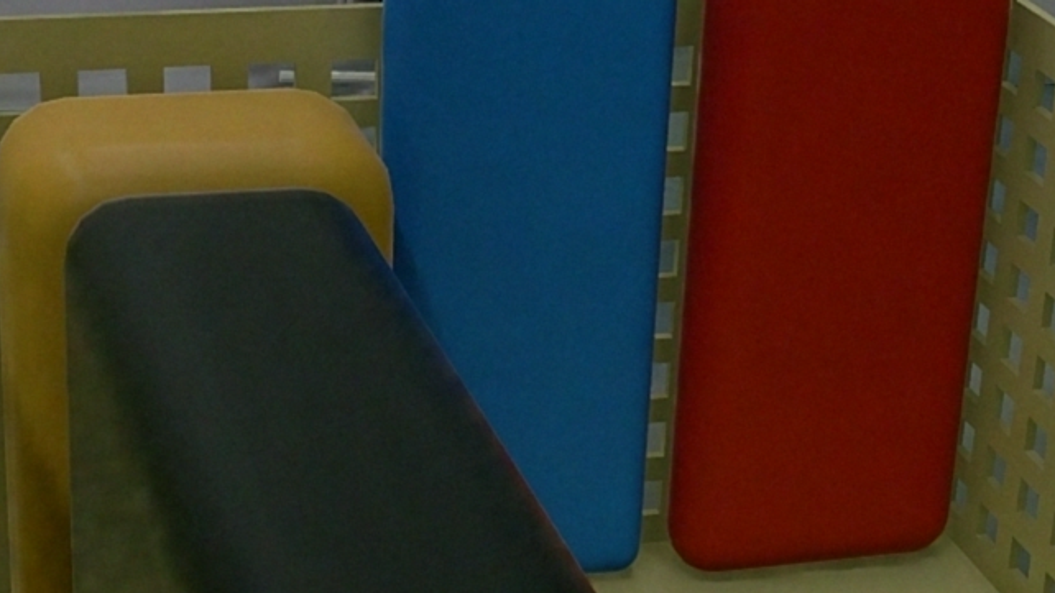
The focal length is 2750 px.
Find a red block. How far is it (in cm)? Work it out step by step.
Pixel: (773, 472)
Endpoints: (683, 273), (975, 294)
Span in pixels = √((975 - 683)² + (294 - 273)²) = 293 px
Real span ≈ 5.4 cm
Distance from the camera = focal length · real span / span in pixels = 2750 · 5.4 / 293 = 50.7 cm
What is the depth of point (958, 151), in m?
0.479
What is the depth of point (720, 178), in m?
0.470
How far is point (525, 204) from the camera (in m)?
0.465
